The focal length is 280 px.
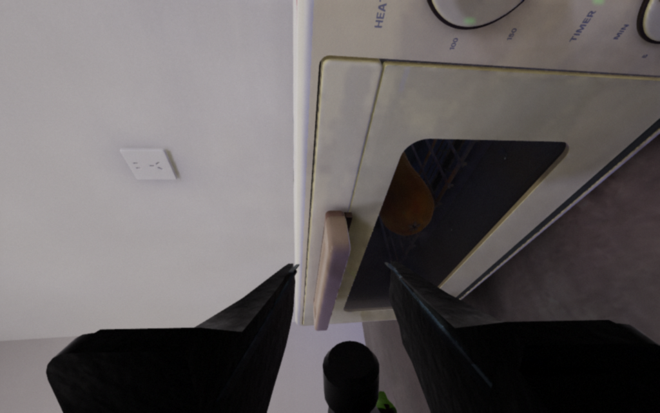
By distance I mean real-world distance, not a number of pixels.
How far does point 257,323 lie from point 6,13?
0.607m

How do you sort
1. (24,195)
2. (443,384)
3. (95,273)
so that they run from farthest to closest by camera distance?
(95,273) > (24,195) > (443,384)

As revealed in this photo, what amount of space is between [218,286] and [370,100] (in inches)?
44.33

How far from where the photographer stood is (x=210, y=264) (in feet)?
3.141

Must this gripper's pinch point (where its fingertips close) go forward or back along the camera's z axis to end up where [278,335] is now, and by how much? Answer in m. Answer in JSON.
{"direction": "back", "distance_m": 0.030}

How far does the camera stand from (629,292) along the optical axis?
17.6cm

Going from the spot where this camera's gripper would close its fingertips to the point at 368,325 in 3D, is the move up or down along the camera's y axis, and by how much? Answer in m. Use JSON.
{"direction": "down", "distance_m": 0.298}

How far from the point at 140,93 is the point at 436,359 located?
23.60 inches

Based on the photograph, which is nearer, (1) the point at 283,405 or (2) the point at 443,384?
(2) the point at 443,384

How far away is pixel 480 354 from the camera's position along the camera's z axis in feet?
0.217

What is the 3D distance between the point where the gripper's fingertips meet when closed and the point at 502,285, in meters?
0.229

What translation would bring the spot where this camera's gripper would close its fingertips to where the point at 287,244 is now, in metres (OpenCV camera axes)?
(-0.144, 0.091, 0.773)

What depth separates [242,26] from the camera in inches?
16.94

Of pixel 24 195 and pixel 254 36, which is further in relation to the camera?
pixel 24 195

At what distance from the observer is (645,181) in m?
0.168

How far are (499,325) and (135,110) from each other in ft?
2.082

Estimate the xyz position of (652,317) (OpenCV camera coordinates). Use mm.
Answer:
(189, 65, 165)

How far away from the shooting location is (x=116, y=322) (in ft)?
4.145

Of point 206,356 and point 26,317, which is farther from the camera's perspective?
point 26,317

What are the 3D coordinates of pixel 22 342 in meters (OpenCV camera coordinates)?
(-1.419, 0.630, 1.301)

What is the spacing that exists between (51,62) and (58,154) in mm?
210

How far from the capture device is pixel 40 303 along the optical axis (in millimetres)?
1056

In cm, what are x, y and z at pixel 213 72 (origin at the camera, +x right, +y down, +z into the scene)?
(-19.8, -22.7, 47.9)

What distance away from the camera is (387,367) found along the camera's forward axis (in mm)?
631

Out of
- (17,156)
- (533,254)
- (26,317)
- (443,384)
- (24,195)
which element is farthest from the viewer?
(26,317)

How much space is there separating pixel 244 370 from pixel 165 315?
1.441 meters

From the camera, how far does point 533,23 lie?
0.305 feet
